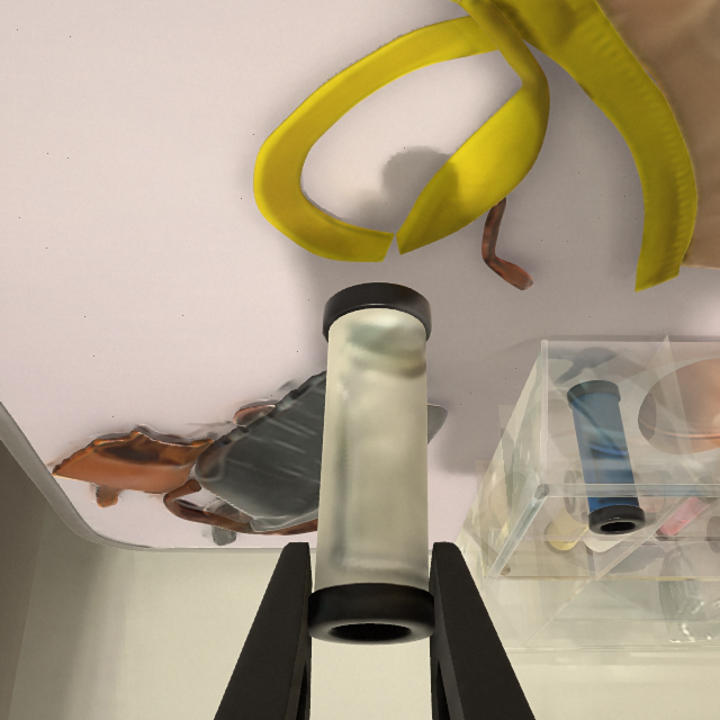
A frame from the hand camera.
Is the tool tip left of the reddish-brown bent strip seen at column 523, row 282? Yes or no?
yes

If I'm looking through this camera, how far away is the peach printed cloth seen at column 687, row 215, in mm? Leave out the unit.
207

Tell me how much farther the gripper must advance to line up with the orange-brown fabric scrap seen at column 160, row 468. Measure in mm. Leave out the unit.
149

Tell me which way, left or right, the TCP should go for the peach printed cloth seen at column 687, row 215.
right

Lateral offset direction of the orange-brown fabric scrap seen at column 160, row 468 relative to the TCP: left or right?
left

